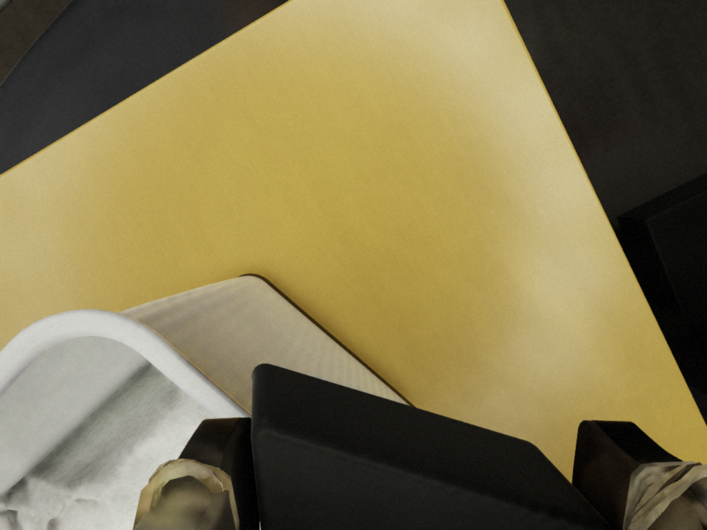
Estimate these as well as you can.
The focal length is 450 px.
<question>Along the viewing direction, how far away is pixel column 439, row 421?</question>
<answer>About 66 millimetres.</answer>
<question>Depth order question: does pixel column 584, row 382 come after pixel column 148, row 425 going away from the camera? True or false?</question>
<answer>True.</answer>
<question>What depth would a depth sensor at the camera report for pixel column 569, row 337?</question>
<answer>About 267 millimetres.</answer>
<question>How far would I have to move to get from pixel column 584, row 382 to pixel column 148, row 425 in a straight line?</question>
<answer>About 241 millimetres.</answer>
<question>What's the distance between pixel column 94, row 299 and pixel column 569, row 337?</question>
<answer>About 278 millimetres.</answer>
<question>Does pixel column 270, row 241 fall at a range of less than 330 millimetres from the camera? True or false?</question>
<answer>True.</answer>
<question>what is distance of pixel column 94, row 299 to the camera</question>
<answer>About 259 millimetres.</answer>
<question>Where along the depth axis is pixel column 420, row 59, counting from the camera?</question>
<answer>About 243 millimetres.</answer>
